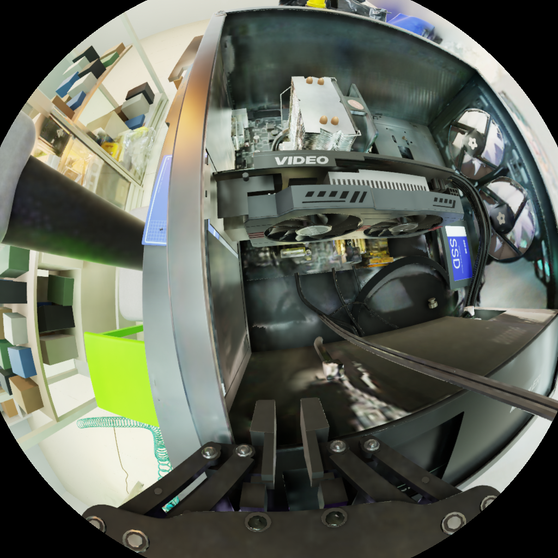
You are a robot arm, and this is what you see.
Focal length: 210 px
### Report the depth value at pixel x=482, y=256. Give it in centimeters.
19.2 cm

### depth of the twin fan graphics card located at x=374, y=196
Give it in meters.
0.119 m

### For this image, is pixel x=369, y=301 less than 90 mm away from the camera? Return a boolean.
False

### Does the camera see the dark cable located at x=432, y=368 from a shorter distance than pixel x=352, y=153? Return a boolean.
True

